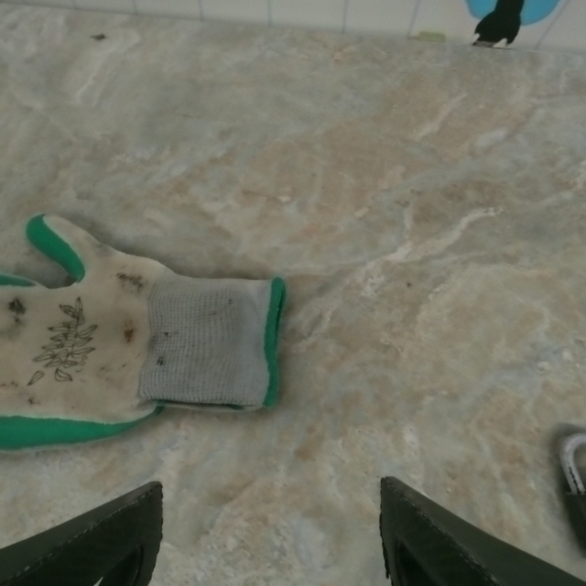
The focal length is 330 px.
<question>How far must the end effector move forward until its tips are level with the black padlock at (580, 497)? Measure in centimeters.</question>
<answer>5.5</answer>
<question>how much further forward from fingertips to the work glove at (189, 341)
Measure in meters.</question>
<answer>0.082</answer>
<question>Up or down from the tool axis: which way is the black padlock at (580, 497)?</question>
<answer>down</answer>
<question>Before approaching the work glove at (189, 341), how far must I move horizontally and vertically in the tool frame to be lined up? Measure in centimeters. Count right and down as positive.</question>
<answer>[-4.7, -2.4]</answer>
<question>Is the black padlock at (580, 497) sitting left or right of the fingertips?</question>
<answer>right</answer>
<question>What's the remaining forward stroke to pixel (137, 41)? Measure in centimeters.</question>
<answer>24.5</answer>
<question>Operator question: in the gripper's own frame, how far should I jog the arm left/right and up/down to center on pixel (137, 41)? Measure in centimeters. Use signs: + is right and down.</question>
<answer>[-14.1, -27.4]</answer>
